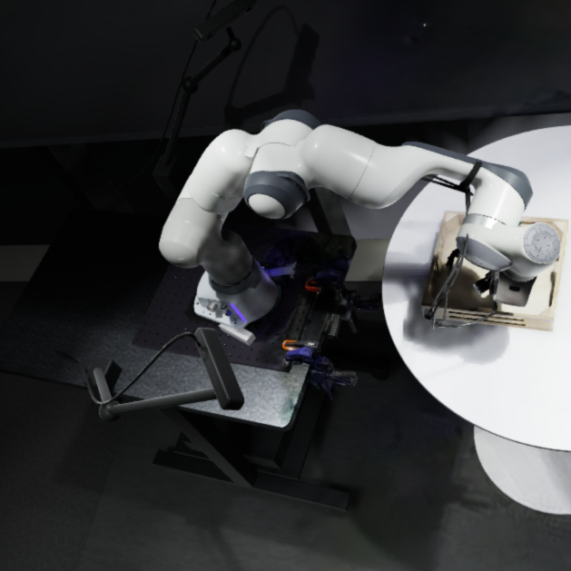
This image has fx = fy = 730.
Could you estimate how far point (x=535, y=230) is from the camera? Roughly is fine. 4 feet
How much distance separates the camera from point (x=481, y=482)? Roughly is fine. 8 feet
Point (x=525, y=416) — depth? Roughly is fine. 5 feet
